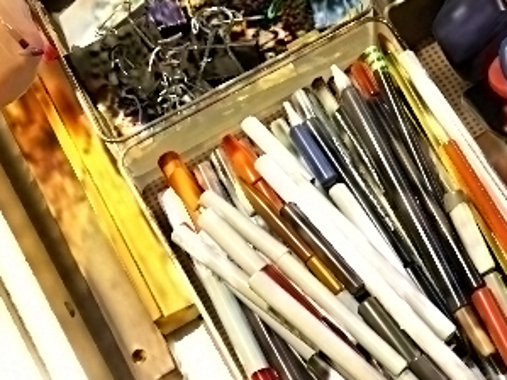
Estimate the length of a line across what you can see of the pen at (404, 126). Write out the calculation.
Physical size ~ 7.6 cm
Edge pixels: (370, 47), (433, 193)
Size in pixels = sqrt((433 - 370)**2 + (193 - 47)**2) = 159 px
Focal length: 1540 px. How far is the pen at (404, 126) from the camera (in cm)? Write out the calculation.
Distance from the camera = focal length * physical size / size in pixels = 1540 * 7.6 / 159 = 73.6 cm
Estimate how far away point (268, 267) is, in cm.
69.5
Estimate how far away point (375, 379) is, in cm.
66.3
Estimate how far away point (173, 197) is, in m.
0.73
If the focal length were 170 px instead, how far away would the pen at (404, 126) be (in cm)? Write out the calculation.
Distance from the camera = focal length * physical size / size in pixels = 170 * 7.6 / 159 = 8.1 cm
